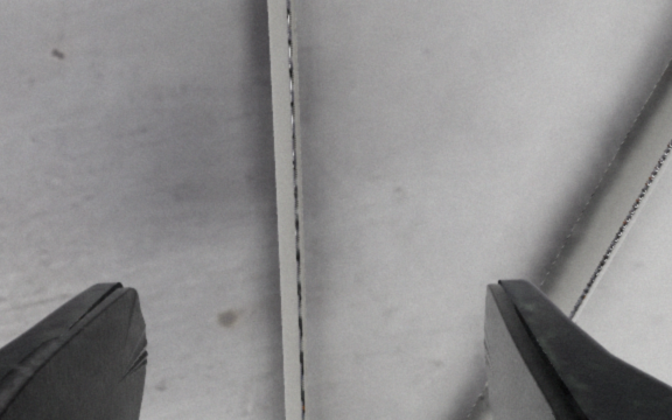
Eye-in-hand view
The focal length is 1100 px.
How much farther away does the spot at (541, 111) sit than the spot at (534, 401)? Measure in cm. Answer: 10.3 cm.
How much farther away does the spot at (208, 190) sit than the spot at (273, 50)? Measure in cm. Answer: 3.0 cm.
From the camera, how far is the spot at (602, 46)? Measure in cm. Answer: 20.6 cm.
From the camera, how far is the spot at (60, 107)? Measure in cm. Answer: 21.0 cm.
